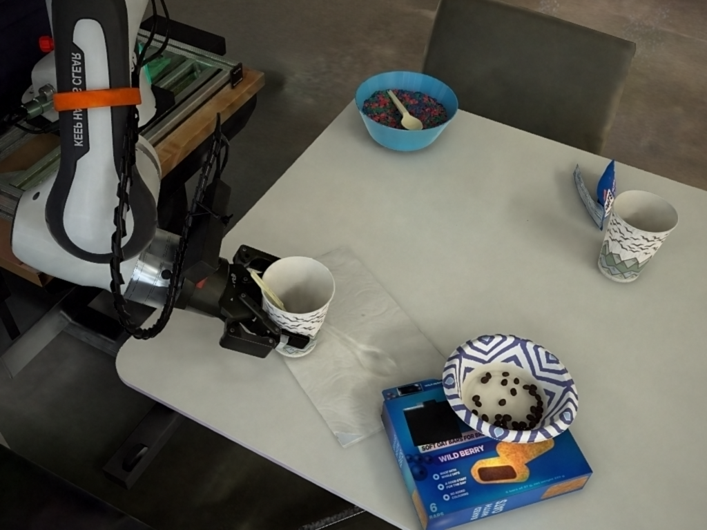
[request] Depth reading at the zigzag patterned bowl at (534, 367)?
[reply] roughly 83.8cm
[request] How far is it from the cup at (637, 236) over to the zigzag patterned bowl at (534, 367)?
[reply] roughly 25.4cm
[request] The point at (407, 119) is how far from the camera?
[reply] roughly 119.0cm
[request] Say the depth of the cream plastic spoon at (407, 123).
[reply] roughly 118.5cm
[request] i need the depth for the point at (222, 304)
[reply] roughly 81.4cm
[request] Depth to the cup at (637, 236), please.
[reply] roughly 94.5cm
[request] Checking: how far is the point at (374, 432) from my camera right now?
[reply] roughly 83.8cm
